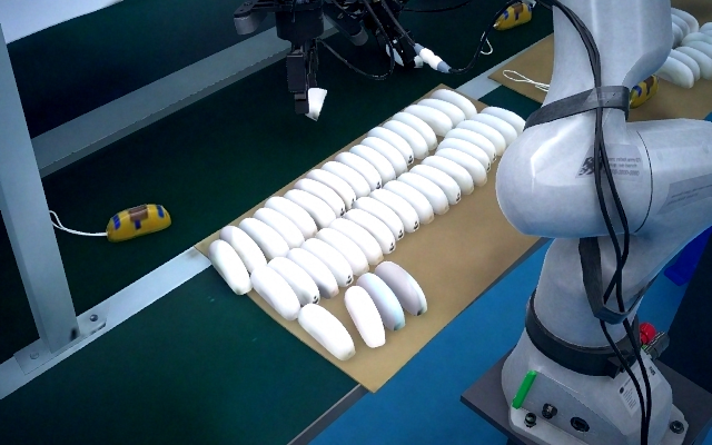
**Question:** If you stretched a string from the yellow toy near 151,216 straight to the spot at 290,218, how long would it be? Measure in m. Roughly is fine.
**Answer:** approx. 0.2 metres

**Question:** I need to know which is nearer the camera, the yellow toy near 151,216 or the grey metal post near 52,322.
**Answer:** the grey metal post

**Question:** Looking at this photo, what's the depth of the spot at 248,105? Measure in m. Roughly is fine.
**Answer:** approx. 1.5 metres

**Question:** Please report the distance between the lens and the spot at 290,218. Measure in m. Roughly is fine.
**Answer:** approx. 1.3 metres

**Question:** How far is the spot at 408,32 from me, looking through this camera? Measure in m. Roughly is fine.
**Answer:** approx. 1.6 metres

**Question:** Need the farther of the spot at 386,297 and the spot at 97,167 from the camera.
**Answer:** the spot at 97,167

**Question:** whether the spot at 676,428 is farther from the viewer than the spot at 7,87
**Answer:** yes

